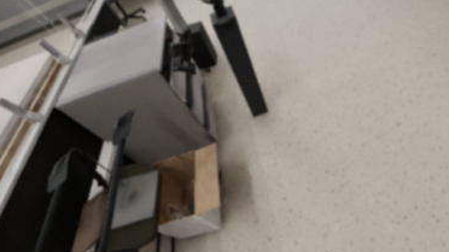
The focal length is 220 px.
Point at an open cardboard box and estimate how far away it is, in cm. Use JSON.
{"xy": [182, 185], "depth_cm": 171.3}
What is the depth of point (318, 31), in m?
2.364
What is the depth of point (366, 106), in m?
1.707
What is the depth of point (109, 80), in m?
1.208
